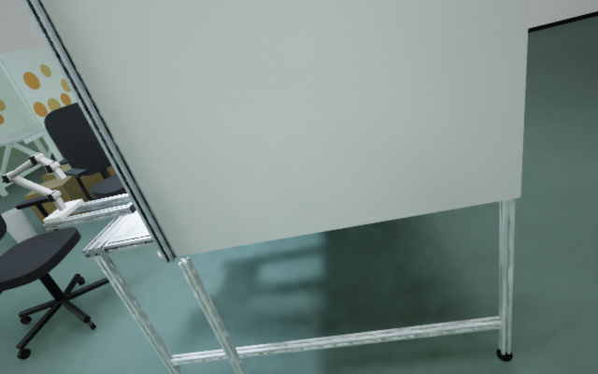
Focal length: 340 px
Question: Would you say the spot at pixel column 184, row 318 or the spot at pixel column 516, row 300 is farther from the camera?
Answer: The spot at pixel column 184, row 318.

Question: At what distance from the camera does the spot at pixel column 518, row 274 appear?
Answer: Approx. 158 cm.

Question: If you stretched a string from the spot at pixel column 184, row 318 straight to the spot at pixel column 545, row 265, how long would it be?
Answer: Approx. 183 cm.

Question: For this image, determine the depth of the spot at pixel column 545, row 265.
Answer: Approx. 159 cm.

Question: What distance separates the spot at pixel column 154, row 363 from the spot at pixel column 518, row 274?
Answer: Approx. 177 cm.

